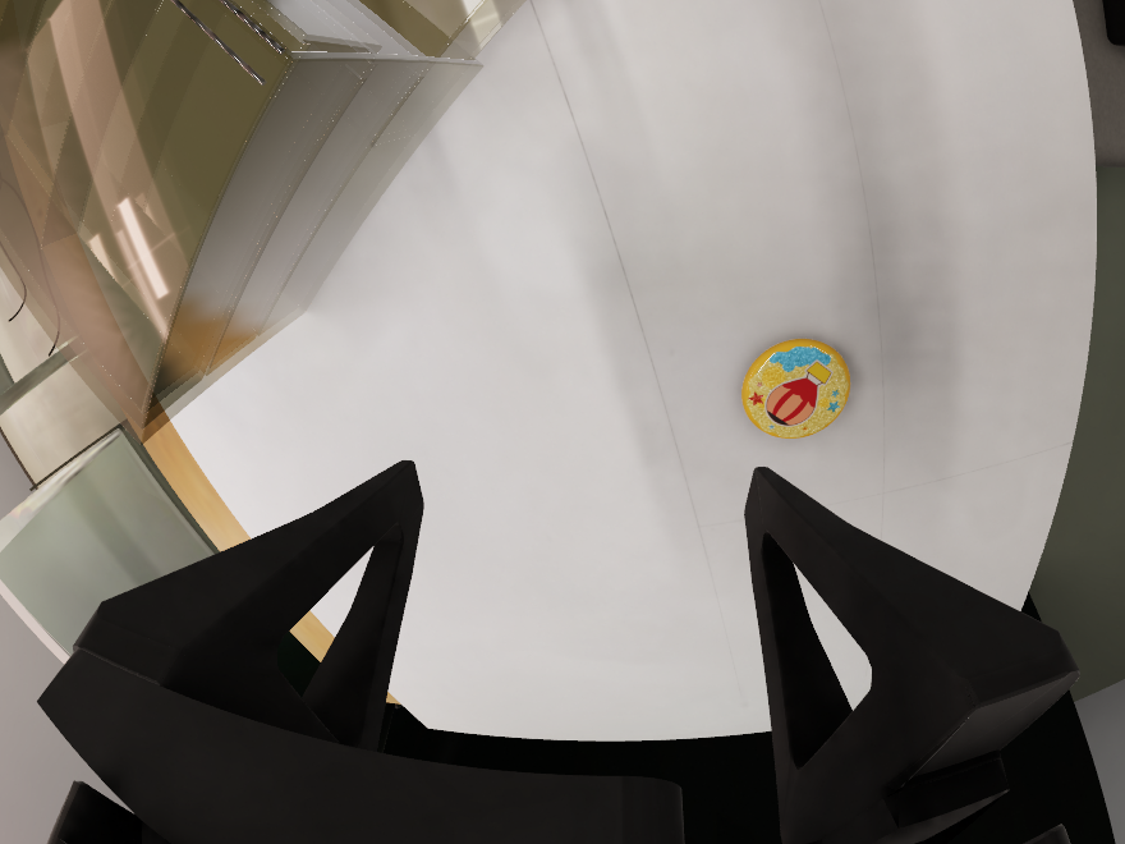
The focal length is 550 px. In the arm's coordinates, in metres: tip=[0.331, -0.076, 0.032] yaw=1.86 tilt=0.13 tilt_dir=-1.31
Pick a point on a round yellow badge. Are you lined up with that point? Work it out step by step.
Round yellow badge: at (813, 394)
Going straight down, the gripper lands at: (622, 316)
Error right in the image ≈ 0.075 m
Error up in the image ≈ -0.024 m
Image right, in the arm's axes = (cos(yaw), sin(yaw)) = (cos(1.86), sin(1.86)) = (-0.285, 0.958)
Image up, in the arm's axes = (-sin(yaw), cos(yaw)) = (-0.958, -0.285)
Move = error right * image right + error up * image up = 0.075 * (-0.285, 0.958) + (-0.024) * (-0.958, -0.285) = (0.002, 0.079) m
Goal = tip + move = (0.331, -0.076) + (0.002, 0.079) = (0.333, 0.003) m
Length of the move = sqrt(0.002^2 + 0.079^2) = 0.079 m
Lined up (within 0.02 m)? 0.079 >= 0.02, so no
